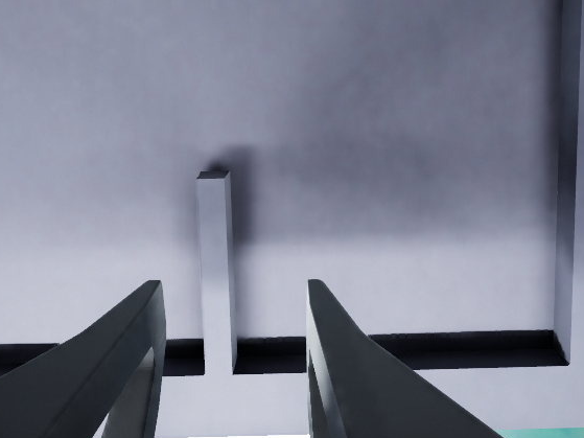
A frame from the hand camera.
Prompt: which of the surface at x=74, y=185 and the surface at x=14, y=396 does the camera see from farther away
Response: The surface at x=74, y=185 is more distant.

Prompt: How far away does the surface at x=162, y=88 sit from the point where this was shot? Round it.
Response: 0.20 m or so.

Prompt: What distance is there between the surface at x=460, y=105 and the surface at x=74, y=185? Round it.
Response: About 0.10 m.

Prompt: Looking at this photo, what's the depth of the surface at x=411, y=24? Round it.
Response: Roughly 0.20 m.

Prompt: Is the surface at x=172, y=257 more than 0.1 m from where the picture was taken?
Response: Yes

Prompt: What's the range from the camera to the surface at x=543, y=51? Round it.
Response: It's roughly 0.20 m from the lens.

